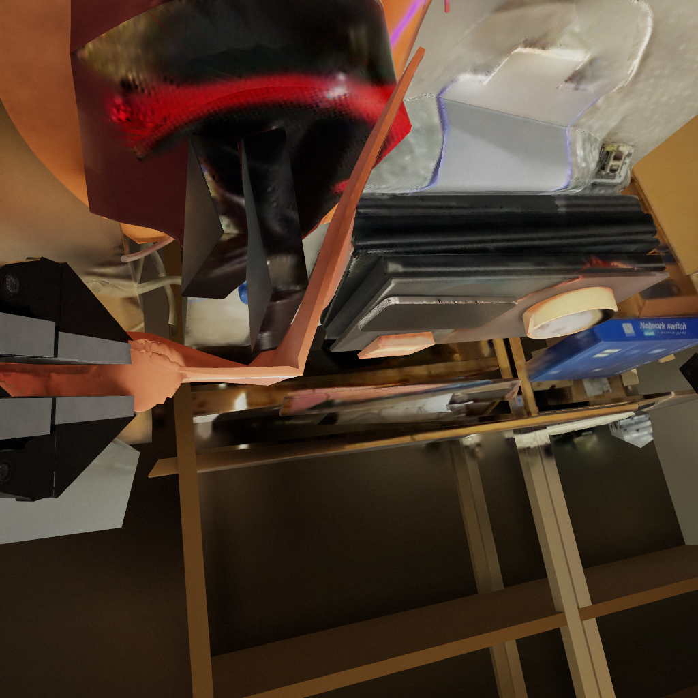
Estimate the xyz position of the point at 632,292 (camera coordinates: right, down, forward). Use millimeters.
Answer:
(328, -66, 621)

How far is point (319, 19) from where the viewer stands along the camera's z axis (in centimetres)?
20.5

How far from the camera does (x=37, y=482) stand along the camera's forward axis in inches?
4.55

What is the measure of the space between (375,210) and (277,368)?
0.352 metres

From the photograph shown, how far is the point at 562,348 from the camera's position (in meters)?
1.406

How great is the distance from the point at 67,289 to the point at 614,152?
585mm

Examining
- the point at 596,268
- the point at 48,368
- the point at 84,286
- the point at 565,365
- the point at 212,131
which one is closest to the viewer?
the point at 84,286

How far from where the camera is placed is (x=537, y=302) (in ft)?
1.932

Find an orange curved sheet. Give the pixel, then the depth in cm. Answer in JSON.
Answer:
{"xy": [148, 387], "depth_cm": 15.9}

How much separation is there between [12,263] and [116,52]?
0.450 ft

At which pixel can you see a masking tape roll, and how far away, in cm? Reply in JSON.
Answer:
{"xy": [553, 313], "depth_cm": 57.7}

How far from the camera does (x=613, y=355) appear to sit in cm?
139.0

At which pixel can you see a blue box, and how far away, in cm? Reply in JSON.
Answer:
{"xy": [620, 341], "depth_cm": 126.3}

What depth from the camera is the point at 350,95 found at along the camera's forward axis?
22.1cm

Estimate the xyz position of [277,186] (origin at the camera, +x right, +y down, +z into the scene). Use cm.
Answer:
(-3.1, -7.0, 23.1)

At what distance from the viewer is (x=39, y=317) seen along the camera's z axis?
0.384 feet

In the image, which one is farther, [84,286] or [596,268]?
[596,268]

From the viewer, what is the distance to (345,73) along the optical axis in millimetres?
215

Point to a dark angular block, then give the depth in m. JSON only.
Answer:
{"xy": [221, 211], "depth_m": 0.212}

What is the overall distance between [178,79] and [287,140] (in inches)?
2.08

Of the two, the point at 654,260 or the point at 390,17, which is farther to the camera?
the point at 654,260
